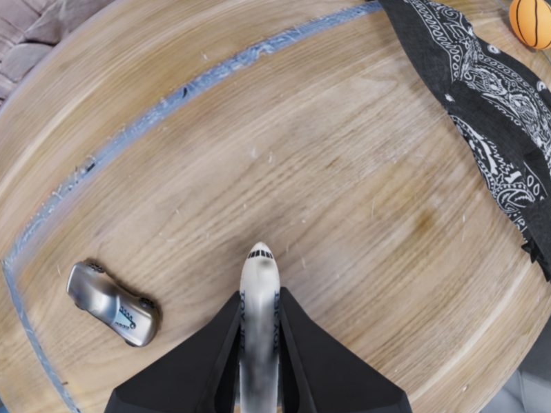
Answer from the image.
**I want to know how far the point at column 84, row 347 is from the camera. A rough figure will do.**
approx. 0.16 m

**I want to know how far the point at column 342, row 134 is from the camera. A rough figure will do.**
approx. 0.20 m

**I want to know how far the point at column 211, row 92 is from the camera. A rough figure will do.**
approx. 0.20 m

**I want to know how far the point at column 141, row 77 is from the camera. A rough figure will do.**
approx. 0.21 m

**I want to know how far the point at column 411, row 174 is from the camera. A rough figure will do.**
approx. 0.19 m

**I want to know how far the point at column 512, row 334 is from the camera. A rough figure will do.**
approx. 0.17 m

